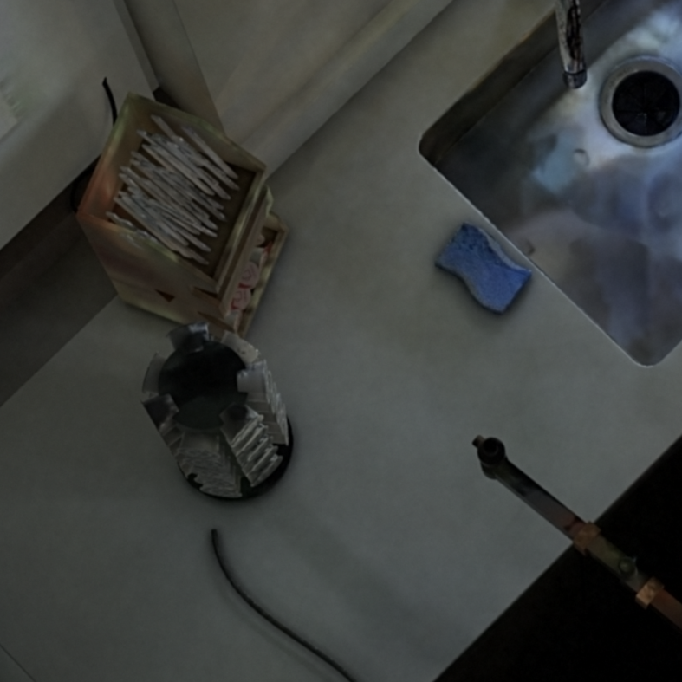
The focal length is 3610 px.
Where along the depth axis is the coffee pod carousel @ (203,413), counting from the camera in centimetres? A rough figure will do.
409 cm
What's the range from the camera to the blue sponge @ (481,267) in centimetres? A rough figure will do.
443 cm
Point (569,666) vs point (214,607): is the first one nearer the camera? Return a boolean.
false
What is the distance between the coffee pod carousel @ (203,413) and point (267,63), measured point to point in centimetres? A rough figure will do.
44 cm
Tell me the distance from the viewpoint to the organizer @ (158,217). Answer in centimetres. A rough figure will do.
412 cm
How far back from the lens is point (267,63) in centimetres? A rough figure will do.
424 cm
